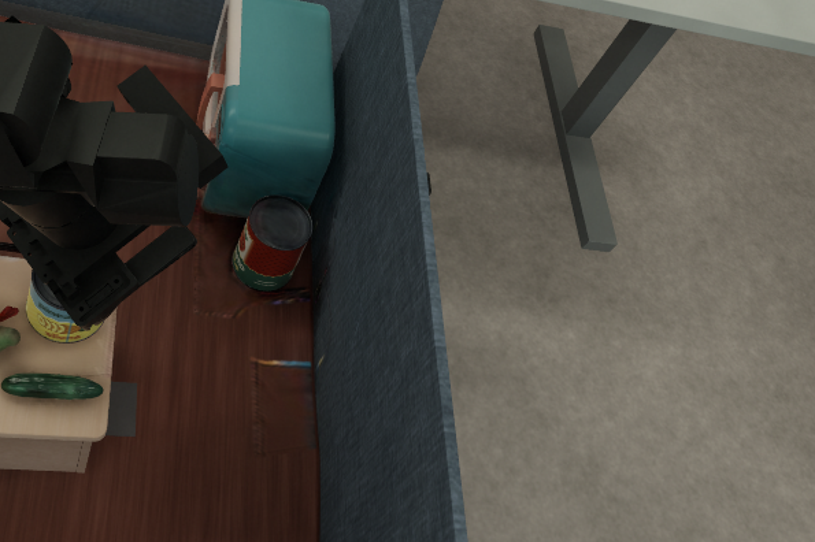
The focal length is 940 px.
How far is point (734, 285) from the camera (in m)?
2.111
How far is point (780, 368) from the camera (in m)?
2.005
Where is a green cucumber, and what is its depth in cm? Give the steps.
Position in the image: (39, 389)
Edges: (1, 383), (103, 388)
Apparent span = sqrt((103 - 1)^2 + (388 - 383)^2) = 102 px
Real span ≈ 7.5 cm
Distance = focal length * real span / apparent span = 940 * 7.5 / 102 = 69.1 cm
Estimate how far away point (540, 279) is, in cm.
195.5
